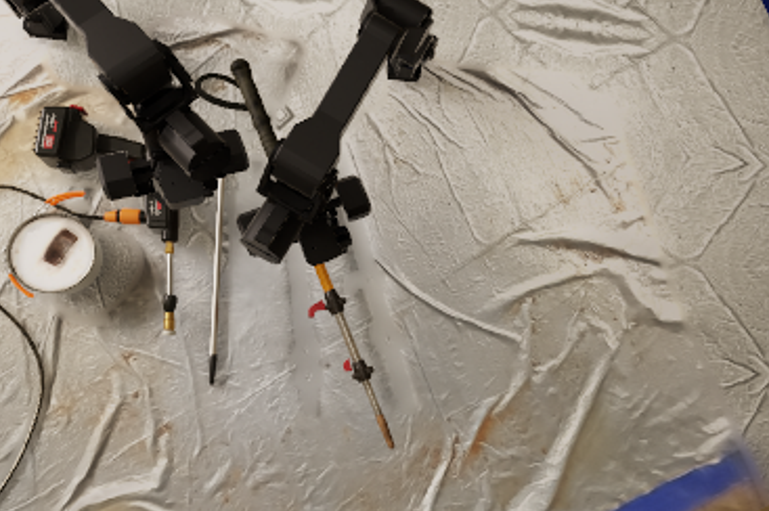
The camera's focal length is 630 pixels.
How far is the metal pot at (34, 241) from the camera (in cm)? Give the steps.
True size ≈ 14.0 cm
Edge pixels: (37, 210), (65, 294)
Apparent size = √((65 - 37)² + (294 - 210)²) = 89 px
Distance = focal length · true size / apparent size = 630 · 14.0 / 89 = 99.1 cm
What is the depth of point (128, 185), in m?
0.80
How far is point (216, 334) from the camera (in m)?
1.06
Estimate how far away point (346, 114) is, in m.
0.74
